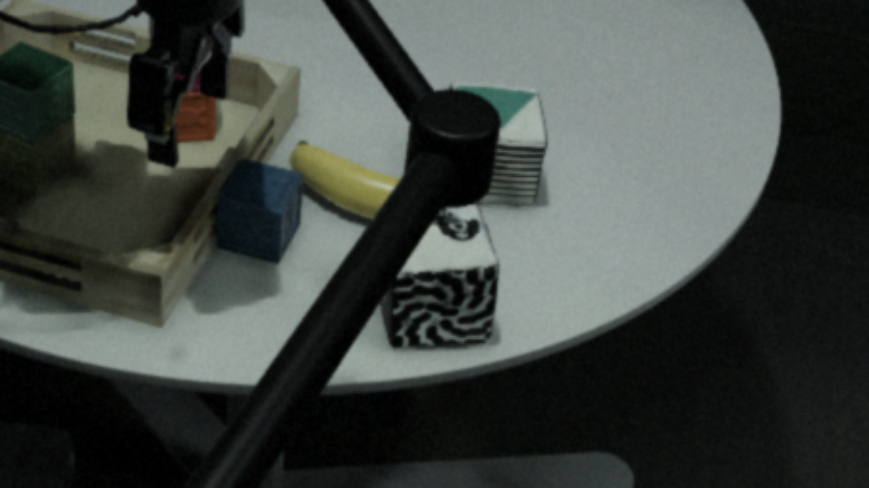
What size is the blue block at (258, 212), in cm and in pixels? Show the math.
True span ≈ 7.4 cm
Endpoints: (247, 256), (270, 166)
Span in the image = √((270 - 247)² + (256 - 166)²) = 93 px
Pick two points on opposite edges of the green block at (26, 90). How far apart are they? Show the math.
True span ≈ 7.4 cm
Endpoints: (9, 134), (42, 50)
Span in the image = √((42 - 9)² + (134 - 50)²) = 90 px
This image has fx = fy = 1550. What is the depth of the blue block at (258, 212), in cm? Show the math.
Distance = focal length × true span / span in the image = 1550 × 7.4 / 93 = 123.3 cm
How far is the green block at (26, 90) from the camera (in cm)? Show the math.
Distance = focal length × true span / span in the image = 1550 × 7.4 / 90 = 127.4 cm
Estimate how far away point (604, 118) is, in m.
1.443
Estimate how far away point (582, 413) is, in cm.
214.1
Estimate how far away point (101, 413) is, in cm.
206.0
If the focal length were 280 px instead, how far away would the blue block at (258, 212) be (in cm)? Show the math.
Distance = focal length × true span / span in the image = 280 × 7.4 / 93 = 22.3 cm
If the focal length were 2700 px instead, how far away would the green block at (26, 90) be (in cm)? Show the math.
Distance = focal length × true span / span in the image = 2700 × 7.4 / 90 = 222.0 cm
